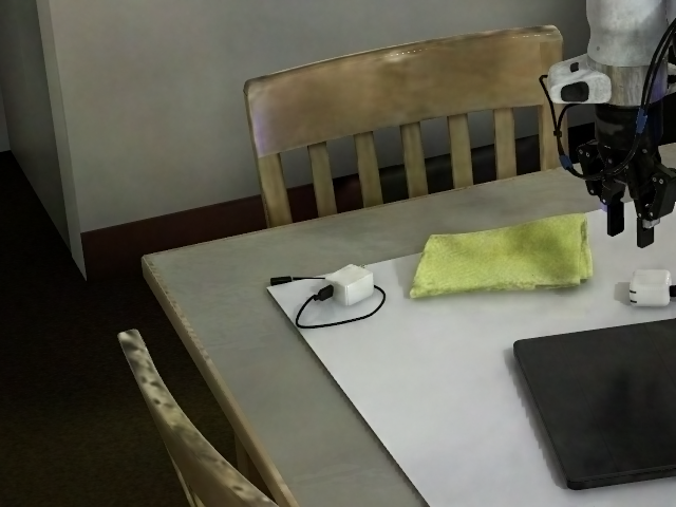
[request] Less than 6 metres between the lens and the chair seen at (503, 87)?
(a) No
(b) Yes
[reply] (b) Yes
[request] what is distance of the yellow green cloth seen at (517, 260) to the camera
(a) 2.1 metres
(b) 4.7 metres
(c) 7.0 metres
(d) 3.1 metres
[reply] (d) 3.1 metres
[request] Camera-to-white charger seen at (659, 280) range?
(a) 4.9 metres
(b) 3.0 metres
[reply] (b) 3.0 metres
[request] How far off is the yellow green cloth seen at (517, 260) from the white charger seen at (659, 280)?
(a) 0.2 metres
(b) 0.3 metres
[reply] (a) 0.2 metres
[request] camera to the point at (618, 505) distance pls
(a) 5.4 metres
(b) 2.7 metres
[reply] (b) 2.7 metres
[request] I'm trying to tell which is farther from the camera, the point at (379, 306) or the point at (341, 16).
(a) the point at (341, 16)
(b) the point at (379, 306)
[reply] (a) the point at (341, 16)
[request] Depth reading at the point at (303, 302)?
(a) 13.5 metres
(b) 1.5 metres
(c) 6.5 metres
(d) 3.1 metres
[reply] (d) 3.1 metres
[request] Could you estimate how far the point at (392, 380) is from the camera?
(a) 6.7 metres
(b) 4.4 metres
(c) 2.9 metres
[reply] (c) 2.9 metres
